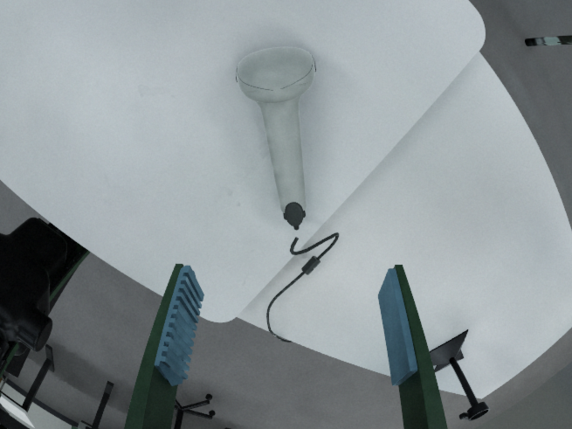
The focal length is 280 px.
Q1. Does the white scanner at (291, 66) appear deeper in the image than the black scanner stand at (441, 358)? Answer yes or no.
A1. no

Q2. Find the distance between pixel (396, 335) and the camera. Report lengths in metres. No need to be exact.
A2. Roughly 0.10 m from the viewpoint.

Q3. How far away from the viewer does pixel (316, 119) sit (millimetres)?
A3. Around 290 mm.

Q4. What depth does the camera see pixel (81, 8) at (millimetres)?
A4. 213 mm or so.

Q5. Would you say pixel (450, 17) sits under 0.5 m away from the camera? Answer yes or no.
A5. yes

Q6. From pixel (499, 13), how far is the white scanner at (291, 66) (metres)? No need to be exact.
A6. About 1.33 m.

